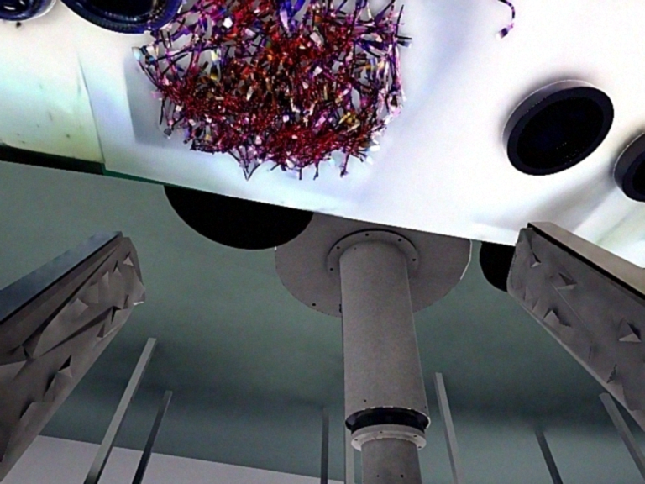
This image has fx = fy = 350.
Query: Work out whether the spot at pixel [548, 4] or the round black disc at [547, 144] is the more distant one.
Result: round black disc at [547, 144]
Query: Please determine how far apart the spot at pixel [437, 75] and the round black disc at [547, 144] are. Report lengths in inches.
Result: 3.9
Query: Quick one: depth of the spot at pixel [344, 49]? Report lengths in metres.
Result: 0.220
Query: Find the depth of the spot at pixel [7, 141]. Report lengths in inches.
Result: 10.8
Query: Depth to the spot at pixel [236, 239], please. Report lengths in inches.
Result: 29.4
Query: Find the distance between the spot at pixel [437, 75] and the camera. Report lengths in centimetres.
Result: 22.8
